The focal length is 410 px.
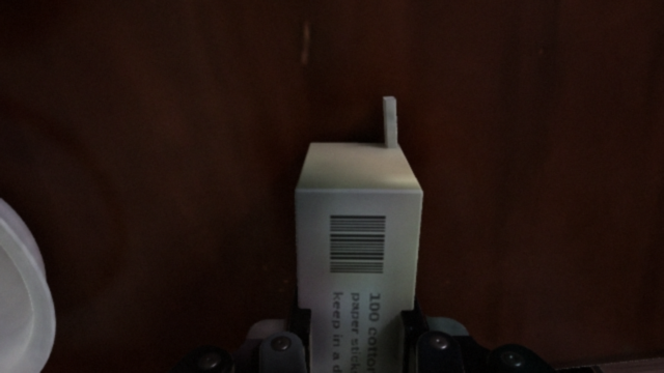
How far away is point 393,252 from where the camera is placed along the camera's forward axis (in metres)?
0.122

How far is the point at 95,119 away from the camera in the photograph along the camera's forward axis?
0.550 feet

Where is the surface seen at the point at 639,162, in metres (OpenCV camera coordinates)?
(0.132, -0.010, 0.176)

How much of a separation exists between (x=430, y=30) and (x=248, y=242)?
120mm

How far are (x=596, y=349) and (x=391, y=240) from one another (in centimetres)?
17.3

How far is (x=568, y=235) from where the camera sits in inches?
7.48

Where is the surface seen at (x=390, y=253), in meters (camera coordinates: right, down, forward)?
(0.018, 0.020, 0.122)

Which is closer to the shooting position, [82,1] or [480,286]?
[82,1]

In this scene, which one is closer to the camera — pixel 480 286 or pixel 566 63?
pixel 566 63

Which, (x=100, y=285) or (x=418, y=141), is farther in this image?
(x=100, y=285)

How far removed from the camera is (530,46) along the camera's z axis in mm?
156

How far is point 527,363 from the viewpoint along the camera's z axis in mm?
107

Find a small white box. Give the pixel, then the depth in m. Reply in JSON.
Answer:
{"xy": [339, 257], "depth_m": 0.123}

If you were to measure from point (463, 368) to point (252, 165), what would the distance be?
0.113 meters

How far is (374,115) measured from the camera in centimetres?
16.7

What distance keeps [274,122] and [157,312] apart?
0.118m

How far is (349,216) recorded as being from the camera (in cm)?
11.8

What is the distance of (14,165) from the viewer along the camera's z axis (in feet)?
0.576
